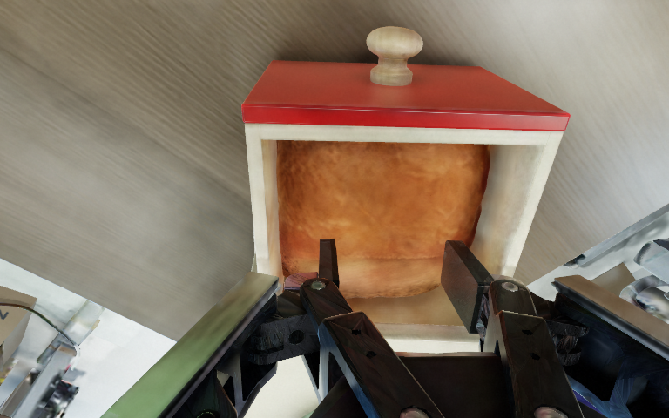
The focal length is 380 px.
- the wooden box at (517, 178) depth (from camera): 158 millimetres
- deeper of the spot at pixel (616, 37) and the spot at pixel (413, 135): the spot at pixel (616, 37)
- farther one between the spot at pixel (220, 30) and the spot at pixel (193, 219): the spot at pixel (193, 219)
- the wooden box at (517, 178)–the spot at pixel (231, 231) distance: 190 millimetres
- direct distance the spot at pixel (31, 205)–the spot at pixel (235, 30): 185 millimetres
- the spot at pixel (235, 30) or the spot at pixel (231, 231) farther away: the spot at pixel (231, 231)
